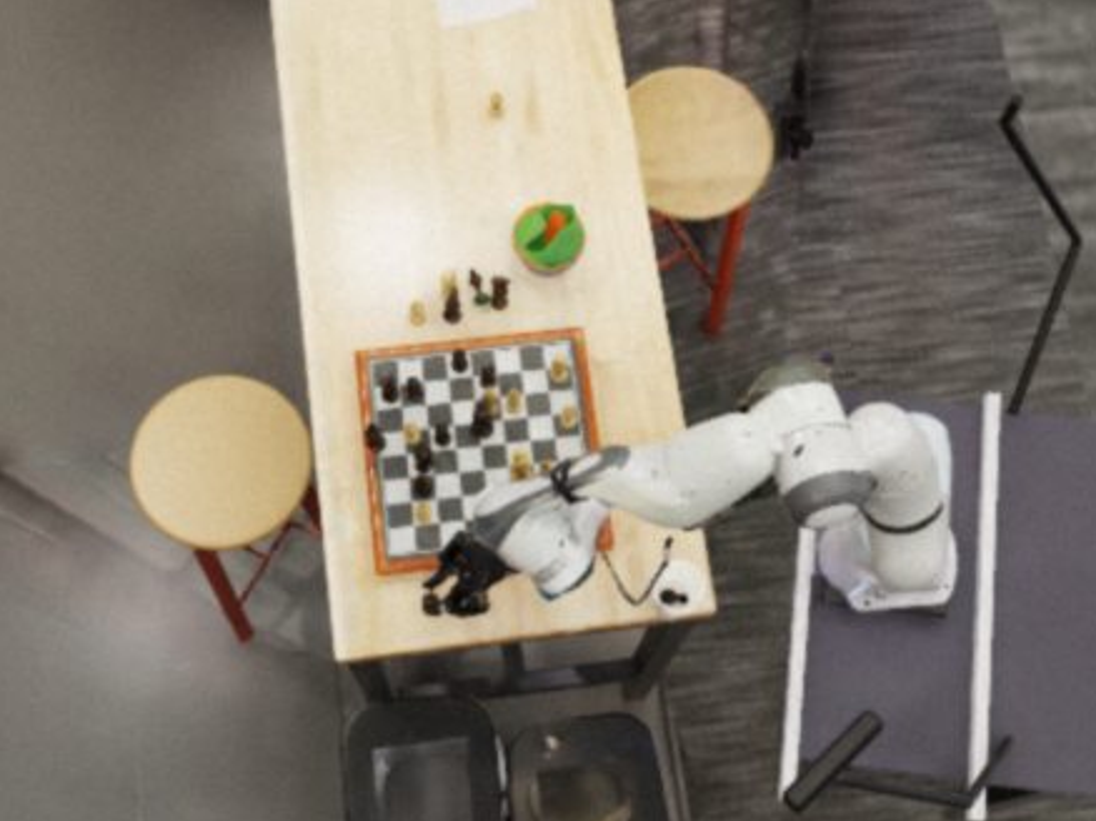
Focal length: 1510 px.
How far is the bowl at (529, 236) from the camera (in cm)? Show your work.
Actual span ≈ 11.0 cm
Edges: (515, 236), (583, 236)
Span in pixels = 583 − 515 = 68 px
Depth = focal length × actual span / span in pixels = 1510 × 11.0 / 68 = 244.3 cm
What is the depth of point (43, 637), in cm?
333.4
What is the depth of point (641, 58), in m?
3.780
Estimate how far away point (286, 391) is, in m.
3.509
